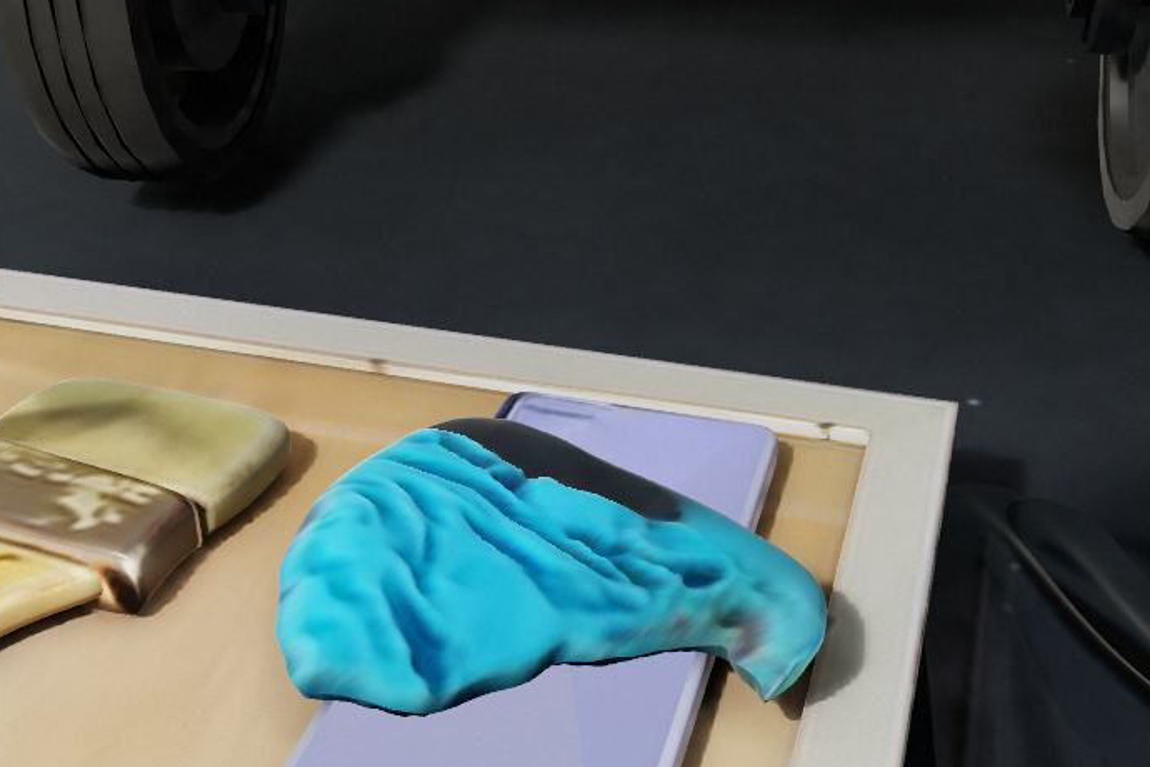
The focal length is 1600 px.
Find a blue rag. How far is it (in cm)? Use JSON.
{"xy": [390, 567], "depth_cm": 32.3}
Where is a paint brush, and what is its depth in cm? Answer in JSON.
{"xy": [69, 477], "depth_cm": 36.7}
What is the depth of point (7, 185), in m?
0.623
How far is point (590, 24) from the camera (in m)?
0.777
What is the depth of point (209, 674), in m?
0.336
